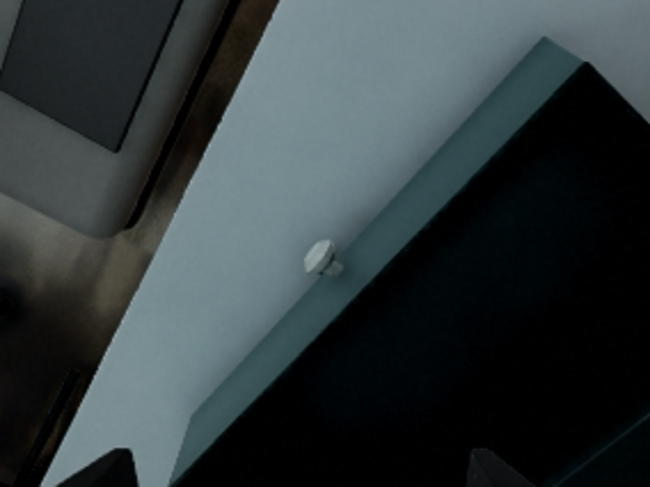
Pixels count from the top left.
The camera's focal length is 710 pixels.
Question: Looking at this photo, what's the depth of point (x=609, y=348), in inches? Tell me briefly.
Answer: About 12.8 inches from the camera.

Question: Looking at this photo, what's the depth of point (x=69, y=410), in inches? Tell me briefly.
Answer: About 50.3 inches from the camera.

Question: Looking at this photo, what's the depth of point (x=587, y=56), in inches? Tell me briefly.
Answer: About 11.2 inches from the camera.

